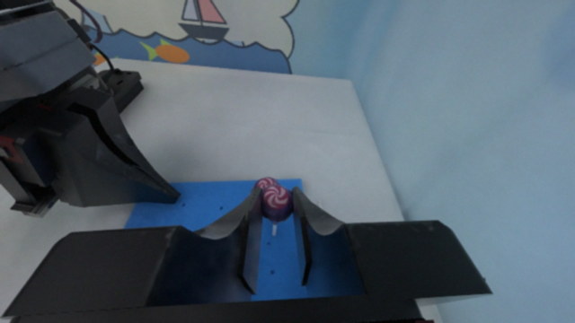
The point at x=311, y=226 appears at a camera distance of 2.9 in.
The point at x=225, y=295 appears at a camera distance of 2.4 in.
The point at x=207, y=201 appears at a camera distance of 8.7 in.
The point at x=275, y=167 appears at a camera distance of 10.9 in.
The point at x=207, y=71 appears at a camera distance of 17.8 in.
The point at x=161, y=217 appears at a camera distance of 8.1 in.
